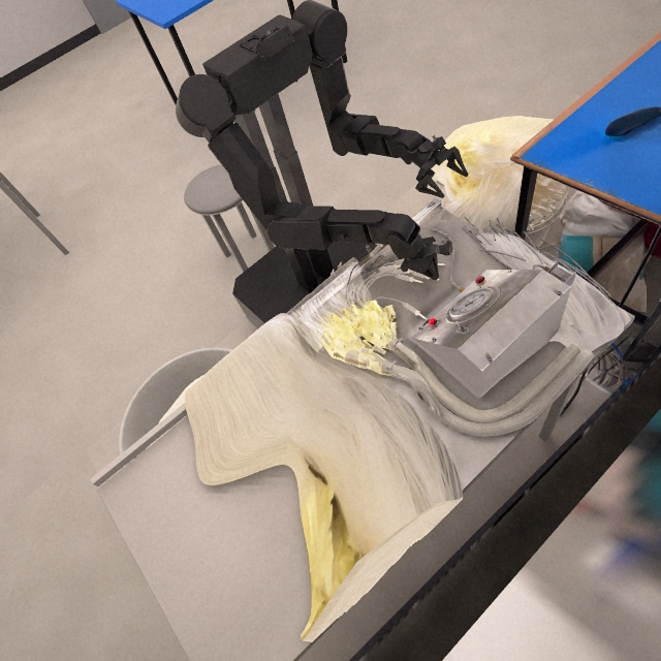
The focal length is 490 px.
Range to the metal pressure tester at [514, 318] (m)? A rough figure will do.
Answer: 1.0 metres
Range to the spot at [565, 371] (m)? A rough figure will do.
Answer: 1.1 metres
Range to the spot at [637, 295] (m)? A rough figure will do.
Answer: 1.8 metres
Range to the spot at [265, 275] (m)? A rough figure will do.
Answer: 2.2 metres
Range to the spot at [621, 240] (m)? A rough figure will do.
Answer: 1.9 metres
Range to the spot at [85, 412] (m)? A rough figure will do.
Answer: 2.3 metres
